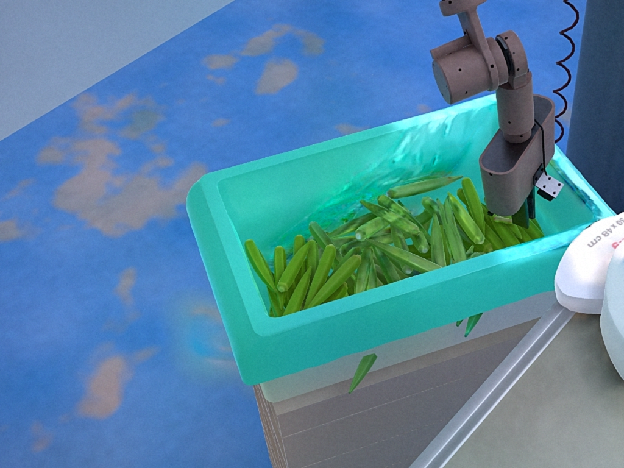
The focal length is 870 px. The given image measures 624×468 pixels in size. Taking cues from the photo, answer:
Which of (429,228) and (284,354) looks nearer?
(284,354)

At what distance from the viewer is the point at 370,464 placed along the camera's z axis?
1.430 metres

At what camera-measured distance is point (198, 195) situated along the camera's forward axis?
1.361 meters

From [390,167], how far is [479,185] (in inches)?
7.29

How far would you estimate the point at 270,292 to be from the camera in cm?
135.9

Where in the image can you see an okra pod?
(466,183)

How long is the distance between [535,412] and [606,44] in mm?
1000

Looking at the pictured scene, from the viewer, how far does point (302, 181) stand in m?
1.409

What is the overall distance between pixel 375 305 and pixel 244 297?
0.179 m

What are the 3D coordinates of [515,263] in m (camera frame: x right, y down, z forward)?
(0.278, 0.040, 1.193)

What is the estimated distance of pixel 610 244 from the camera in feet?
3.723

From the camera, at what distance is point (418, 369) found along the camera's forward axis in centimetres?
129.7

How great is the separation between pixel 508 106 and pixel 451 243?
300mm

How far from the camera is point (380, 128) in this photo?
4.684 feet

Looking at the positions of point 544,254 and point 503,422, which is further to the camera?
point 544,254

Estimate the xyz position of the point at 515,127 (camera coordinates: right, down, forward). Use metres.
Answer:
(0.266, -0.140, 1.141)

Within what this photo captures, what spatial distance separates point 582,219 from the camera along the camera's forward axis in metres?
1.266

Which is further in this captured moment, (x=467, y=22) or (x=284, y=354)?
(x=284, y=354)
